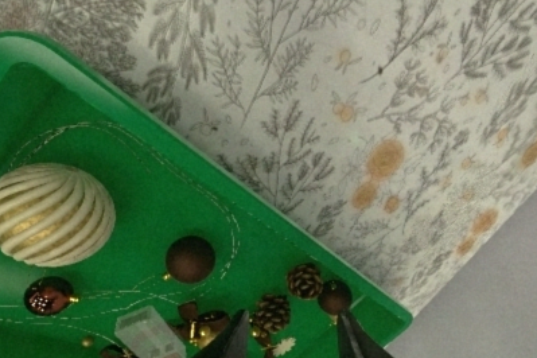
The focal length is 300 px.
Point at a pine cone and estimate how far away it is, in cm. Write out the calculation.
Position in the image: (307, 275)
Edge pixels: (302, 263), (307, 299)
Size in the image = √((307 - 302)² + (299 - 263)²) = 36 px
Real size ≈ 3.5 cm
Distance from the camera = focal length · real size / size in the image = 300 · 3.5 / 36 = 29.2 cm
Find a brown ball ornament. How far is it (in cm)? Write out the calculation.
Position in the image: (185, 264)
Edge pixels: (165, 254), (215, 267)
Size in the image = √((215 - 165)² + (267 - 254)²) = 52 px
Real size ≈ 3.9 cm
Distance from the camera = focal length · real size / size in the image = 300 · 3.9 / 52 = 22.5 cm
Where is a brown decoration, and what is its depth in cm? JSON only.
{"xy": [267, 322], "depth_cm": 30.3}
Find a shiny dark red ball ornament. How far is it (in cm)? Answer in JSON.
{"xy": [49, 290], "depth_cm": 22.1}
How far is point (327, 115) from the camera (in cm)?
24.7
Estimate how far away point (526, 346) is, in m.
0.360
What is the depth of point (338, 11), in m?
0.209
